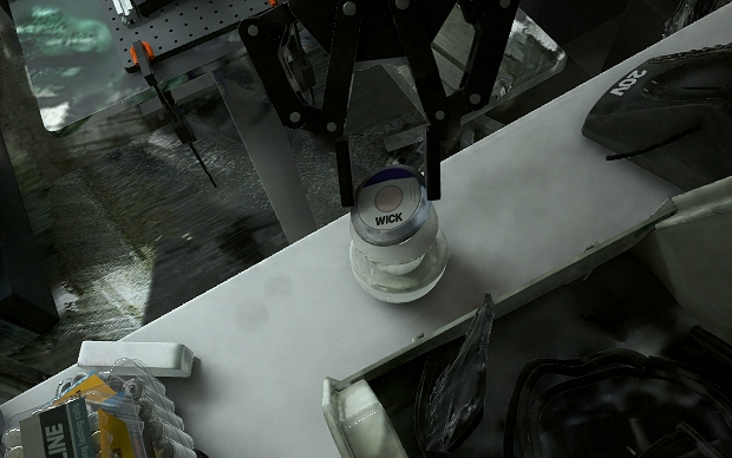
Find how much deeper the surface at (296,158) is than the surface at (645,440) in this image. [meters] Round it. 1.8
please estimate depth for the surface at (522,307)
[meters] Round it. 0.3
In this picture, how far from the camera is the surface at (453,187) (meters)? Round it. 0.4
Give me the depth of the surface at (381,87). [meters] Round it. 2.2
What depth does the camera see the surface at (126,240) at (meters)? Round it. 2.0
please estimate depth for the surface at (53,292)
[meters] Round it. 1.9
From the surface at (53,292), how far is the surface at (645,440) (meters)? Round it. 2.0
